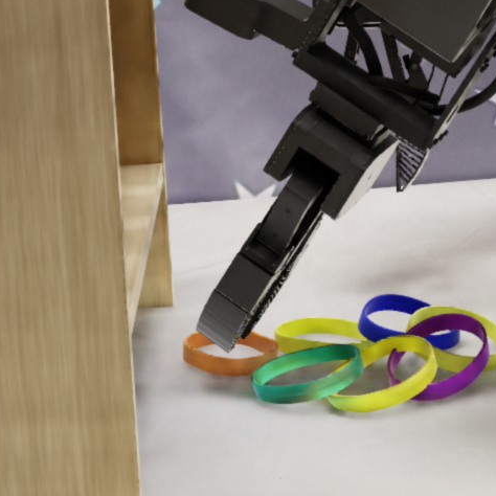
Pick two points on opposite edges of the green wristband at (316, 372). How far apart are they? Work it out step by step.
Physical size ~ 6.9 cm
Edge pixels: (254, 388), (362, 361)
Size in pixels = sqrt((362 - 254)**2 + (388 - 361)**2) = 111 px
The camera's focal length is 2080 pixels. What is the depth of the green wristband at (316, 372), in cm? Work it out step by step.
Distance = focal length * physical size / size in pixels = 2080 * 6.9 / 111 = 129.3 cm
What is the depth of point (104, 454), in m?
1.11
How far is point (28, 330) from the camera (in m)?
1.09
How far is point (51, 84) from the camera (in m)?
1.06
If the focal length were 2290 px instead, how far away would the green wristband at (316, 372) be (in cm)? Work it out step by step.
Distance = focal length * physical size / size in pixels = 2290 * 6.9 / 111 = 142.4 cm
